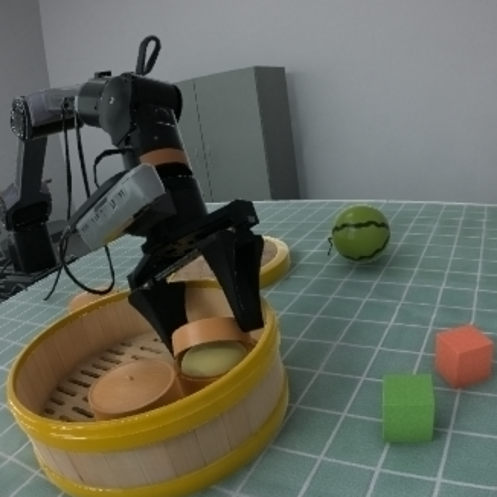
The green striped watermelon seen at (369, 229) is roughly 7.4 cm across.
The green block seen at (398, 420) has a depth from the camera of 28.8 cm.
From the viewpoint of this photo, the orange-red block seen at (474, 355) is 33.0 cm away.
